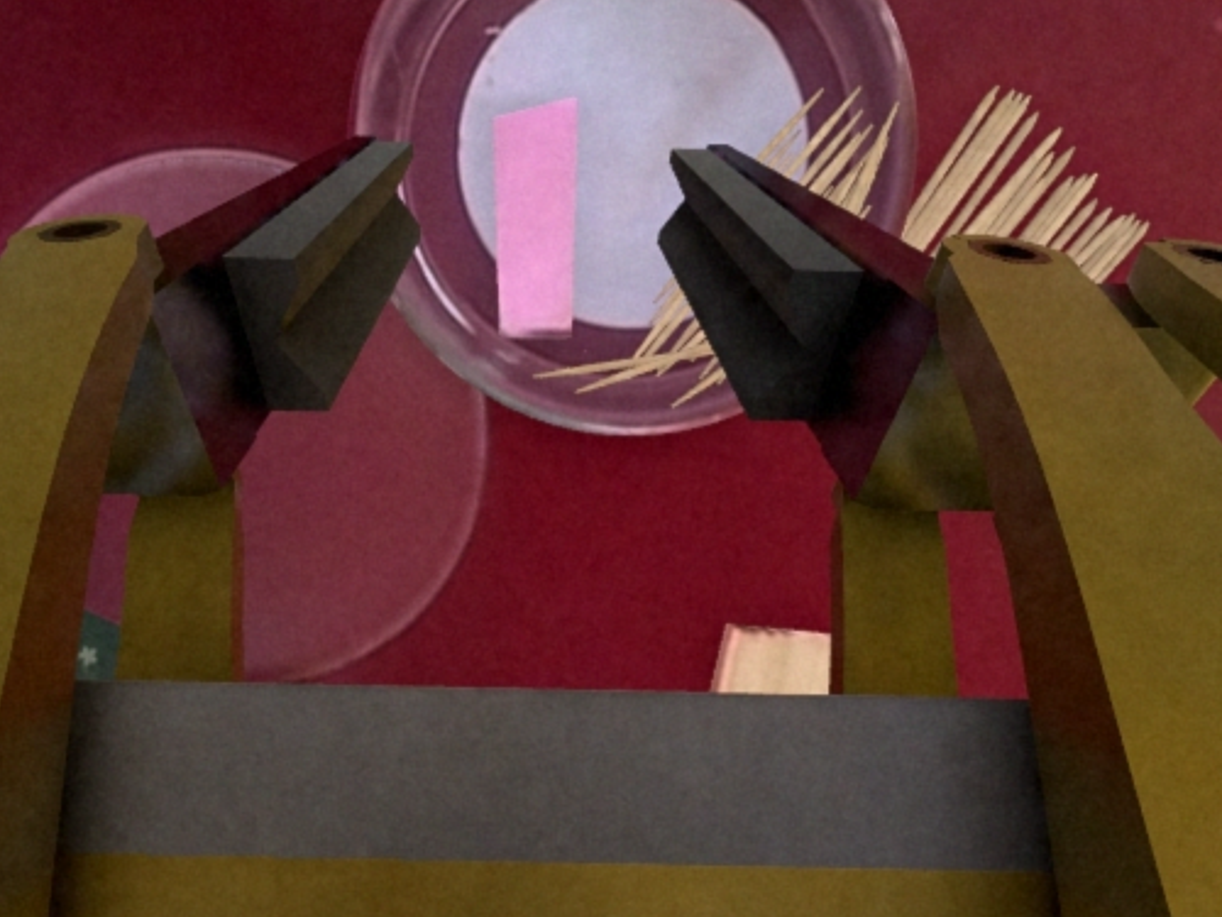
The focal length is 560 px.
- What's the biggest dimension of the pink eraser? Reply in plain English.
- The span of the pink eraser along its longest direction is 58 mm.
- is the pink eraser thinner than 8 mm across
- no
